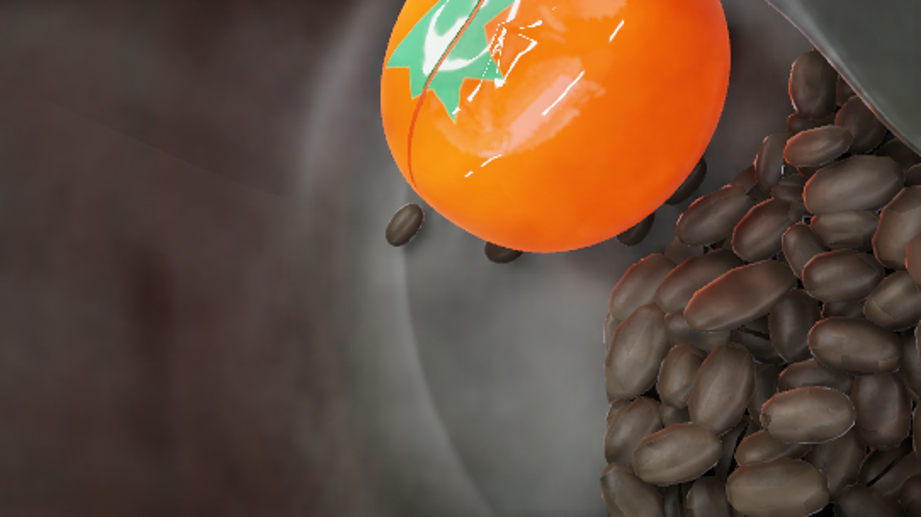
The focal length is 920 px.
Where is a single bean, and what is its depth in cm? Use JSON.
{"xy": [405, 225], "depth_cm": 19.8}
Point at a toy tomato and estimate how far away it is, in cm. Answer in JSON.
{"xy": [524, 142], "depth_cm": 13.6}
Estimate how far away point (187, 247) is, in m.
0.189
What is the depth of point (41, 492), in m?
0.135
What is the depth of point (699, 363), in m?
0.141
